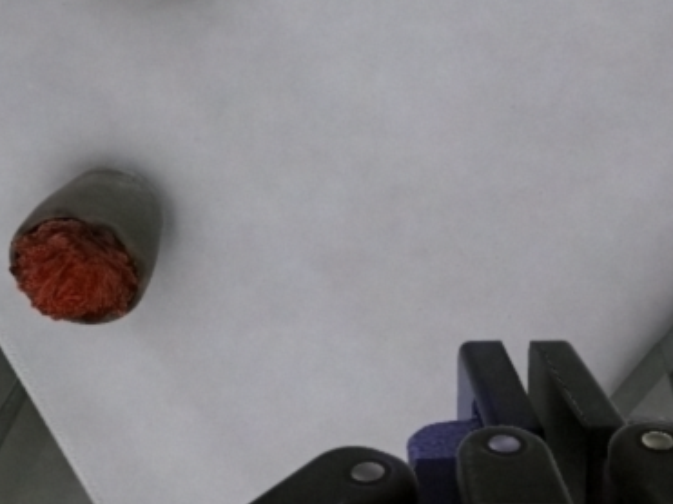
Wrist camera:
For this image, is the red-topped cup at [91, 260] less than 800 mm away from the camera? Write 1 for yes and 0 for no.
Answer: 1
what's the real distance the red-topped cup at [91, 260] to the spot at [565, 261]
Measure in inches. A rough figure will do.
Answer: 9 in
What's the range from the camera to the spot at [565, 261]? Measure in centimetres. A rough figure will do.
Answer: 46 cm
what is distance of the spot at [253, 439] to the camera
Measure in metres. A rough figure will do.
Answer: 0.54 m
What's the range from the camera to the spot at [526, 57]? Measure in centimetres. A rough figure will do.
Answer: 40 cm
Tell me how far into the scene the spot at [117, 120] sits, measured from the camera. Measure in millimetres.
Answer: 438 mm
